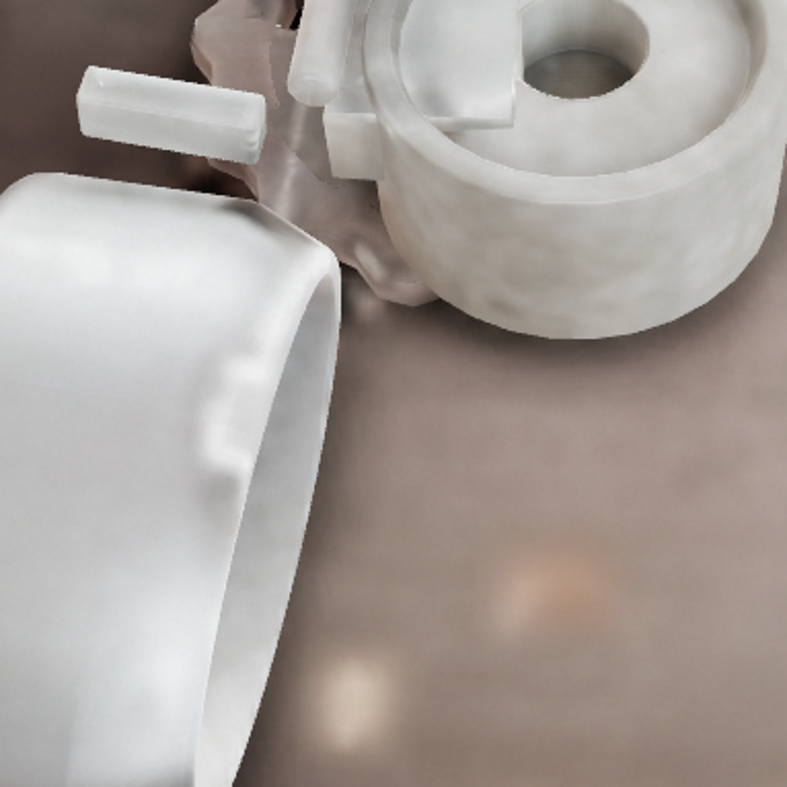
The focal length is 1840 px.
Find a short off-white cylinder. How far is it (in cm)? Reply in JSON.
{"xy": [644, 99], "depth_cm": 20.6}
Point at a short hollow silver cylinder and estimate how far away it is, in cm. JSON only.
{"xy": [148, 607], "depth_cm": 16.6}
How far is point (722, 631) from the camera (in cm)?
20.2
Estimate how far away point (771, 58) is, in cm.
20.4
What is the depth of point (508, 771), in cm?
19.6
